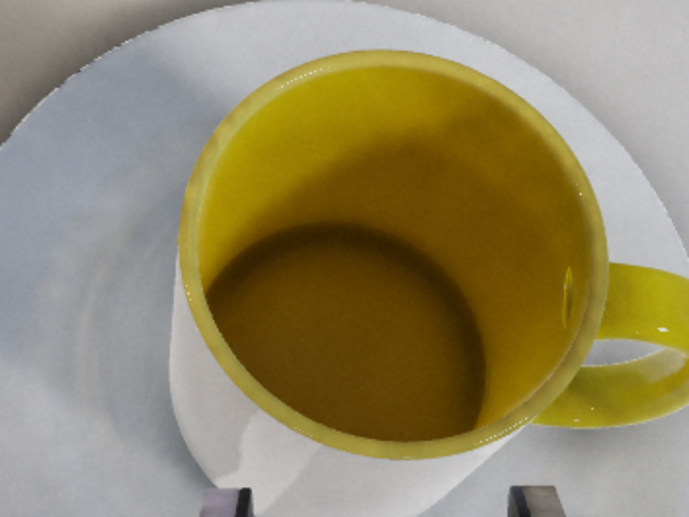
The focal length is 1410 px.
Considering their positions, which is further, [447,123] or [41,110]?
[41,110]

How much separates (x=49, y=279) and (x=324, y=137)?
0.08 metres

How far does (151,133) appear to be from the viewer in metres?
0.36

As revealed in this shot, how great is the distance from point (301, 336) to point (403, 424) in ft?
0.11

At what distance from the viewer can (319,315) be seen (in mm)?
348

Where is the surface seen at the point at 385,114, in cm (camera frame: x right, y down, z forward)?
(0.9, -3.0, 29.4)

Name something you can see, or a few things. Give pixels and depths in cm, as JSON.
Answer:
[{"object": "mug", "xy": [414, 348], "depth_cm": 34.9}]

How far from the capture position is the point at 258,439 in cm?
26.8

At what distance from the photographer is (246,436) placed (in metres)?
0.27

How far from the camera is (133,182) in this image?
0.35 m

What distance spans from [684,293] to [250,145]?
0.295 ft

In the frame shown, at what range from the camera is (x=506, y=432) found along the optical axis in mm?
252

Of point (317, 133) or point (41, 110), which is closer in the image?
point (317, 133)

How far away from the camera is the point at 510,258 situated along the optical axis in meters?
0.31

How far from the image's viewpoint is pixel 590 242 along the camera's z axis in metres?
0.27

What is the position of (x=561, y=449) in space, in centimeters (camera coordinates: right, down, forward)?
(5.3, 4.7, 34.9)
